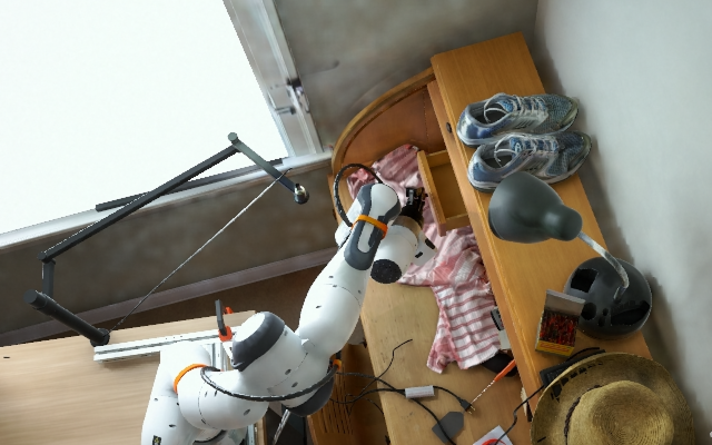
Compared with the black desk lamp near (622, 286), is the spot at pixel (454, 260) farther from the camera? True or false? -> True
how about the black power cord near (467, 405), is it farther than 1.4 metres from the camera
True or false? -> True
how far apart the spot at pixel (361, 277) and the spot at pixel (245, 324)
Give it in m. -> 0.25 metres
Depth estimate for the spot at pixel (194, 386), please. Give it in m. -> 1.49 metres
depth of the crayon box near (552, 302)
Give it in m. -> 1.43 metres
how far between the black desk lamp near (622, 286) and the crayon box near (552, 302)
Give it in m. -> 0.13 metres
